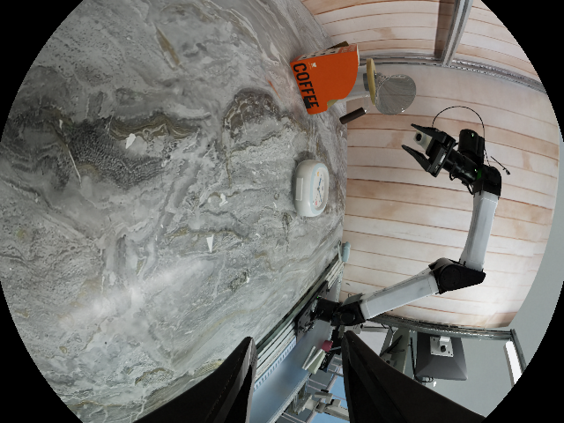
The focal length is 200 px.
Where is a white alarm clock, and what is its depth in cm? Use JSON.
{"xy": [310, 203], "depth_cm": 33.1}
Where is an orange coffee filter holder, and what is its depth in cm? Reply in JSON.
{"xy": [338, 70], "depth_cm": 25.3}
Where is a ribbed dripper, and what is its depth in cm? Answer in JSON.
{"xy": [395, 90], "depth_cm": 35.2}
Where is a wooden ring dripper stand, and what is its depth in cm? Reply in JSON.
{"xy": [371, 67], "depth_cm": 32.1}
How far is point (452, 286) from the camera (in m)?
0.30
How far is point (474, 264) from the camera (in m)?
0.29
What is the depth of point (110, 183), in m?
0.11
